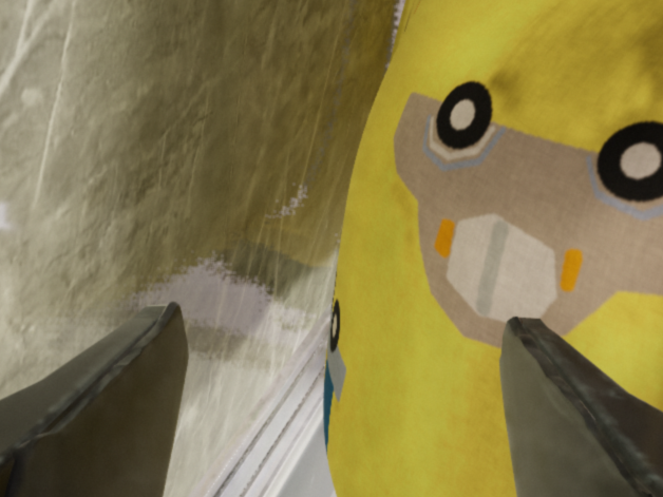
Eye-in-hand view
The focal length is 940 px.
### What is the Euclidean distance between pixel (273, 469) and pixel (235, 386) (cm)?
A string stretched from pixel (273, 469) to pixel (235, 386) would measure 14.3 cm.

### how far is it pixel (383, 303) to pixel (427, 34)
Report lengths in cm.
The estimated distance from pixel (427, 34) to pixel (383, 303) is 7.3 cm.

### What's the depth to pixel (235, 386) (cm)?
Pixel (235, 386) appears at a camera distance of 47.2 cm.

### Depth to pixel (427, 34), please. Report lengths in cm.
From where the picture was taken, pixel (427, 34) is about 24.9 cm away.

### So which is further, pixel (273, 469) or pixel (383, 303)?
As for pixel (273, 469) and pixel (383, 303), the farther away is pixel (273, 469).

